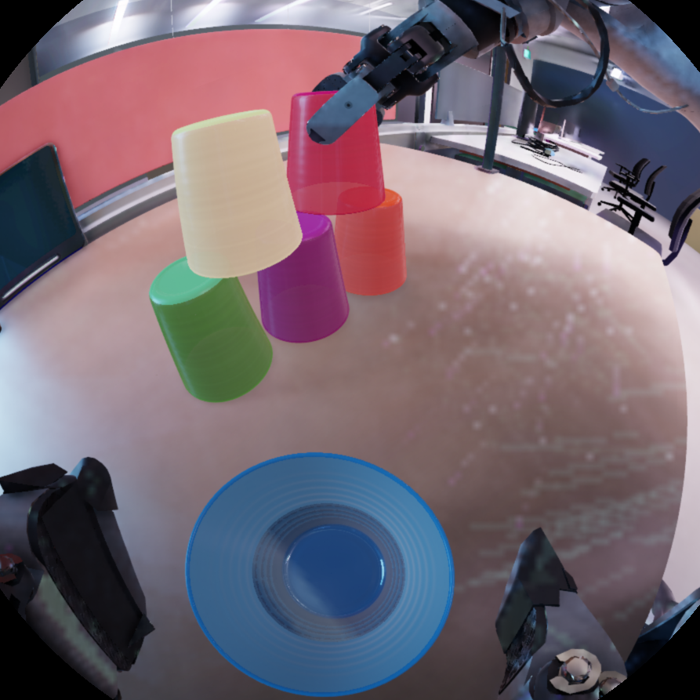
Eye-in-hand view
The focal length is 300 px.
[request] Judging from the image, how far is the pale yellow plastic cup near x=244, y=172 from the blue plastic cup near x=296, y=528? Round it. Tell me briefly.
[reply] About 6in, straight-line.
[request] Out of the pale yellow plastic cup near x=244, y=172 and the green plastic cup near x=238, y=350, which one is the farther away? Tell me briefly.
[reply] It's the green plastic cup.
[request] What is the distance between the green plastic cup near x=238, y=350 and the surface at x=448, y=178, measured point to point? Round it. Tell me briefly.
[reply] My estimate is 23in.
